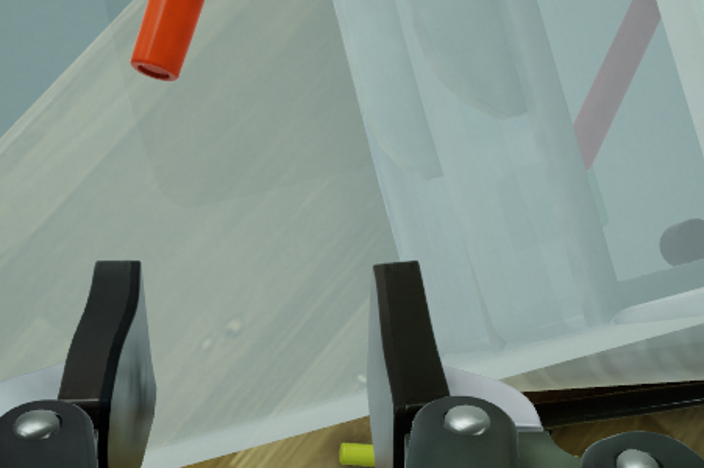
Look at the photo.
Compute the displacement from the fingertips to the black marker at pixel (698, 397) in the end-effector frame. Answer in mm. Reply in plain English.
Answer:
To get to the black marker at pixel (698, 397): 203 millimeters to the right, 216 millimeters down and 284 millimeters forward.
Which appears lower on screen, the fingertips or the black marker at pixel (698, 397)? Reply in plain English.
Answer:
In the picture, the black marker at pixel (698, 397) appears lower than the fingertips.
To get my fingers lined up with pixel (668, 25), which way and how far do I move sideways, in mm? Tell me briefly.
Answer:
It's 88 millimeters to the right.
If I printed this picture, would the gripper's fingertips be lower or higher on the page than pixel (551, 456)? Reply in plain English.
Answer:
In the picture, the gripper's fingertips appear higher than pixel (551, 456).
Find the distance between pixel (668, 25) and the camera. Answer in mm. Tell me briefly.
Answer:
Estimated at 239 millimeters.
